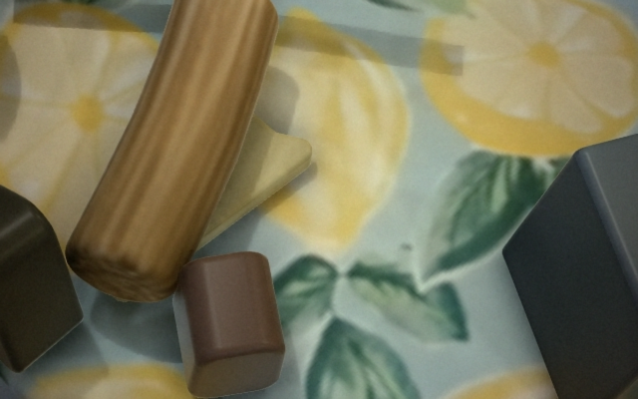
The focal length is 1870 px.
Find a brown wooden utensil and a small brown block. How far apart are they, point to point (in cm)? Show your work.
Brown wooden utensil: at (139, 236), depth ≈ 51.0 cm
Small brown block: at (229, 291), depth ≈ 51.1 cm
Offset in the image plane ≈ 2.9 cm
Depth offset = 51.1 - 51.0 = 0.1 cm
Distance = sqrt(offset in the image plane^2 + depth offset^2) = sqrt(2.9^2 + 0.1^2) = 2.9 cm
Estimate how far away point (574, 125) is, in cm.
57.9
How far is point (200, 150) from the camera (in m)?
0.525
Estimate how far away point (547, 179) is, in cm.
57.1
